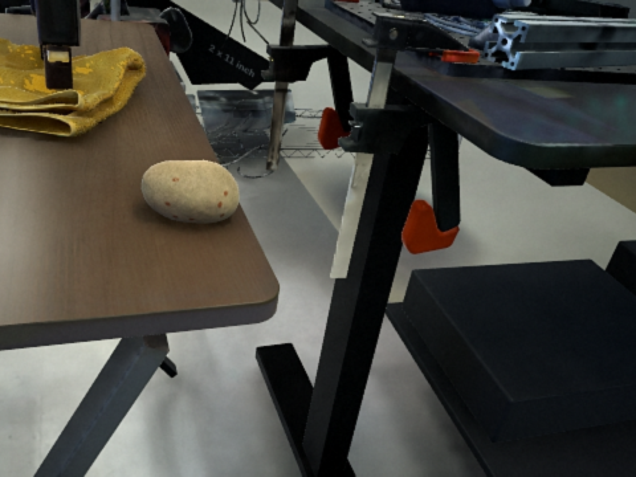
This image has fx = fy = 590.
I want to know how far the surface at 514,243 is from the camera.
1939 mm.
Of the surface at 109,452 and the beige potato seen at 192,199, is the latter farther from the camera?
No.
how much behind the surface at 122,319 is the surface at 228,176
79 mm.
The surface at 457,400 or the surface at 441,208: which one is farther away from the camera?
The surface at 457,400.
